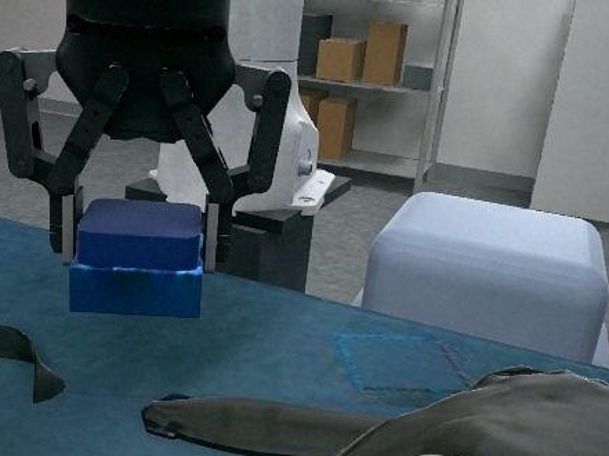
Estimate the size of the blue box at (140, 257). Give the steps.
True span ≈ 6.0 cm
Edge pixels: (76, 254), (201, 260)
Apparent span = √((201 − 76)² + (260 − 254)²) = 125 px
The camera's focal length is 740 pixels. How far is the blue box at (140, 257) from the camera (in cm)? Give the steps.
Distance = focal length × true span / apparent span = 740 × 6.0 / 125 = 35.5 cm
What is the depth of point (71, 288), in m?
0.355
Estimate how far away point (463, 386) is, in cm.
43.5
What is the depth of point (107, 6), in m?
0.310
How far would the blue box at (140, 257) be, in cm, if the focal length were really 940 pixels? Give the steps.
Distance = focal length × true span / apparent span = 940 × 6.0 / 125 = 45.1 cm
